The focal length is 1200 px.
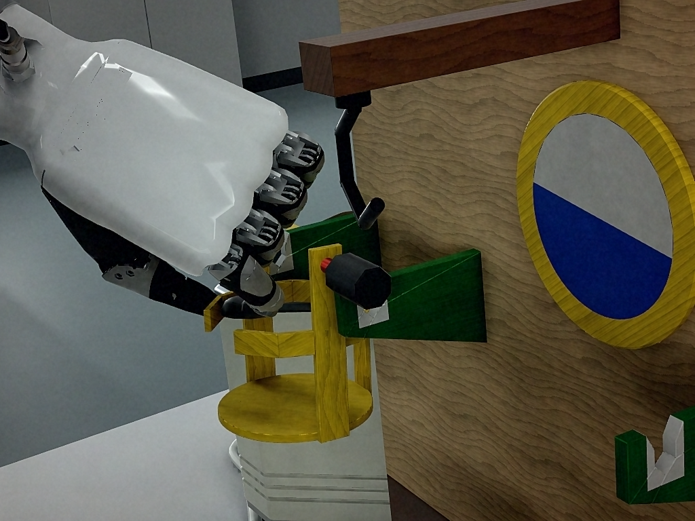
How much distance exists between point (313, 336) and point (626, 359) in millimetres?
136

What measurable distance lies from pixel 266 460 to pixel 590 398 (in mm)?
330

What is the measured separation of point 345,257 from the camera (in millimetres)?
497

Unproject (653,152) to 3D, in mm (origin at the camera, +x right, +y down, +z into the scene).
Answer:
(107, -38, 419)

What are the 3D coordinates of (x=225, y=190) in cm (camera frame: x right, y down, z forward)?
(-5.1, -2.9, 49.9)

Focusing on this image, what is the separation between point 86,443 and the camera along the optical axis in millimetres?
992

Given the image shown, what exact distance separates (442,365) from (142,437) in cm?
45.8

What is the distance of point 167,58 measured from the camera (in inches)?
20.19

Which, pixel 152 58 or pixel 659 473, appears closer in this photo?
pixel 659 473

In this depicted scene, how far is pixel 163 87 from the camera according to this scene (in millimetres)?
503

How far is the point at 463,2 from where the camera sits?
506 mm

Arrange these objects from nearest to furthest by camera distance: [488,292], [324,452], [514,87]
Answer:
[514,87] → [488,292] → [324,452]

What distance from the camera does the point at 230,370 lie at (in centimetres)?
78.6

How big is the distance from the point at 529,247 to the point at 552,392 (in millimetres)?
66

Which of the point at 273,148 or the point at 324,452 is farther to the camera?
the point at 324,452

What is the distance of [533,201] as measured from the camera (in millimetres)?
490

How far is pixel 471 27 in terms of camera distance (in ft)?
1.29
